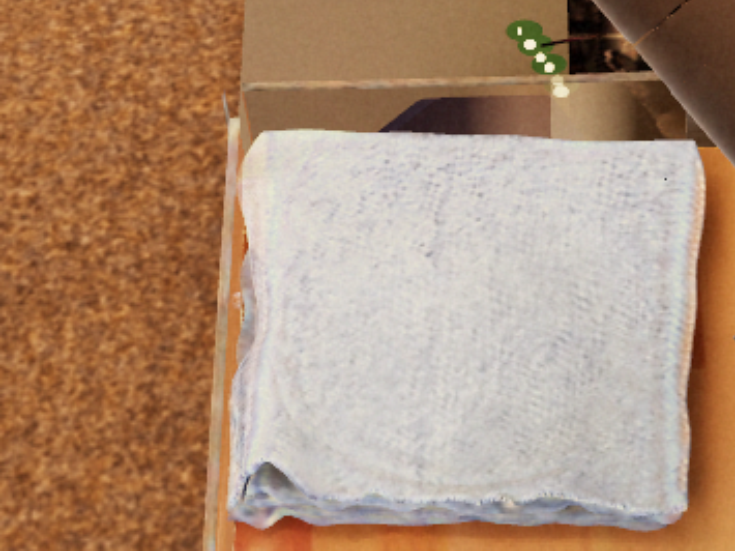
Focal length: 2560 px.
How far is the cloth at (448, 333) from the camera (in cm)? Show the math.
True size ≈ 10.3 cm
Edge pixels: (242, 328), (693, 339)
Size in the image = √((693 - 242)² + (339 - 328)²) = 451 px
Depth = focal length × true size / size in the image = 2560 × 10.3 / 451 = 58.5 cm
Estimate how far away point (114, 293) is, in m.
1.24
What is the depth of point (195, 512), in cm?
116.6
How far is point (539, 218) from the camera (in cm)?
59.5
